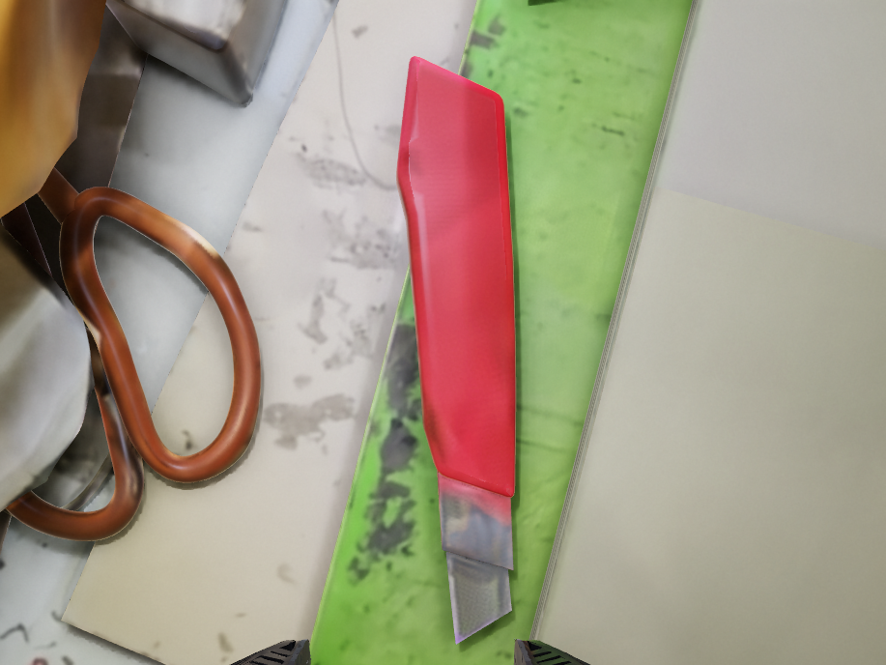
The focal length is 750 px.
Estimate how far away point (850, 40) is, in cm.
23.1
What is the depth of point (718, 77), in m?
0.229
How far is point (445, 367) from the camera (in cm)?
21.8
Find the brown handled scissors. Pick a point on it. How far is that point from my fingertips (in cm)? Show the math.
Where the fingertips would meet: pixel (412, 648), depth ≈ 18.0 cm
Brown handled scissors: pixel (85, 289), depth ≈ 22.6 cm
Ahead = object depth − fingertip depth = 22.6 − 18.0 = 4.6 cm
Right of the fingertips ≈ -9.9 cm
Down from the fingertips ≈ -9.1 cm
Distance = √(ahead² + right² + down²) = √(4.6² + (-9.9)² + (-9.1)²) = 14.2 cm
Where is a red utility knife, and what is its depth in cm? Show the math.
Position in the image: (454, 306)
Edges: (446, 69), (478, 630)
Size in pixels = √((478 − 446)² + (630 − 69)²) = 562 px
Real size ≈ 16.6 cm
Depth = focal length × real size ÷ size in pixels = 750 × 16.6 ÷ 562 = 22.2 cm
